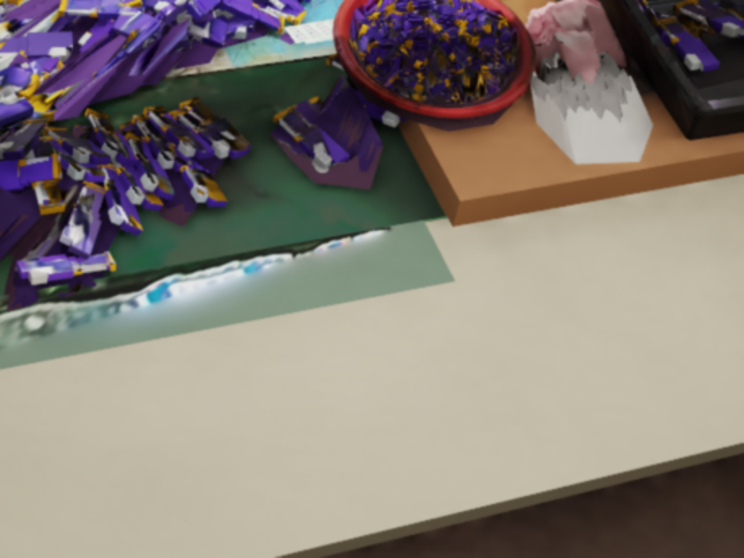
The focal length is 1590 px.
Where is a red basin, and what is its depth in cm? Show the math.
Position in the image: (344, 22)
Edge pixels: (336, 12), (530, 77)
Apparent size = sqrt((530 - 336)^2 + (77 - 12)^2) = 205 px
True size ≈ 32.1 cm
Depth = focal length * true size / apparent size = 1590 * 32.1 / 205 = 249.0 cm
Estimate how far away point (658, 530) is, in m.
2.945
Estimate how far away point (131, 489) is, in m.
1.991
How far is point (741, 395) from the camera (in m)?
2.225
